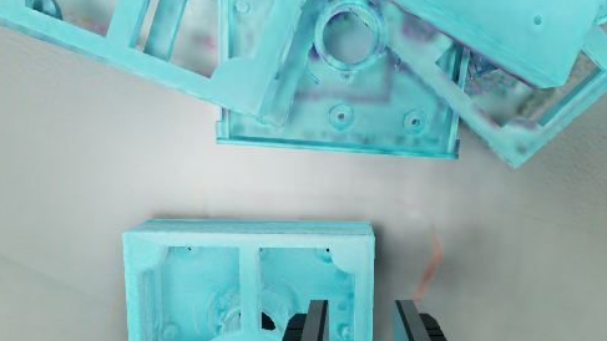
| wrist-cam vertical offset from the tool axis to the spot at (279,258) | 18 mm up |
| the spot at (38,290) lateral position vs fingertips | 145 mm to the left |
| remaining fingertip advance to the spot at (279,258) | 29 mm |
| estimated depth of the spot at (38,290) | 166 mm |
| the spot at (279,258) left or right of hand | Left |
